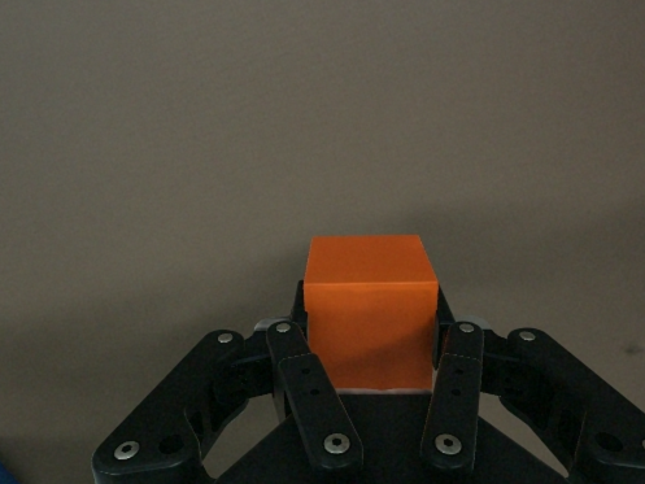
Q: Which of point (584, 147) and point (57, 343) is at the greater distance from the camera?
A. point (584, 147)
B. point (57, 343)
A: B.
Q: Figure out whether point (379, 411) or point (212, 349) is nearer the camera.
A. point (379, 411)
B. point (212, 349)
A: A.
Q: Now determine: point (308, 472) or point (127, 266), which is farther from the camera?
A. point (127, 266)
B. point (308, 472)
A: A.
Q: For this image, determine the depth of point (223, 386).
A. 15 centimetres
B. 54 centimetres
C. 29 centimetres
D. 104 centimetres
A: A.
